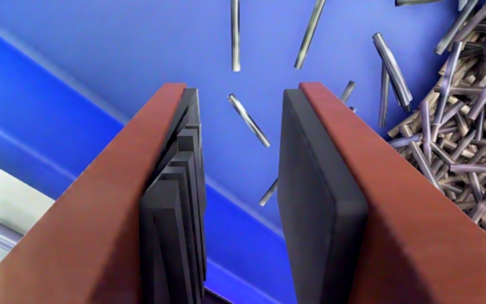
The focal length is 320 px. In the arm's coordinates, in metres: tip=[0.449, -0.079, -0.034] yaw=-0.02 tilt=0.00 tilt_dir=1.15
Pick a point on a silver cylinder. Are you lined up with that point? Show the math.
Silver cylinder: at (244, 115)
Going straight down, the gripper lands at: (239, 84)
Error right in the picture ≈ 0.001 m
Error up in the picture ≈ -0.010 m
Picture right, in the arm's axes = (cos(yaw), sin(yaw)) = (cos(-0.02), sin(-0.02)) = (1.000, -0.020)
Picture up, in the arm's axes = (-sin(yaw), cos(yaw)) = (0.020, 1.000)
Move = error right * picture right + error up * picture up = 0.001 * (1.000, -0.020) + (-0.010) * (0.020, 1.000) = (0.001, -0.010) m
Target = tip + move = (0.449, -0.079) + (0.001, -0.010) = (0.450, -0.089) m
Distance to move = sqrt(0.001^2 + (-0.010)^2) = 0.010 m
Lined up (within 0.02 m)? 0.010 < 0.02, so yes
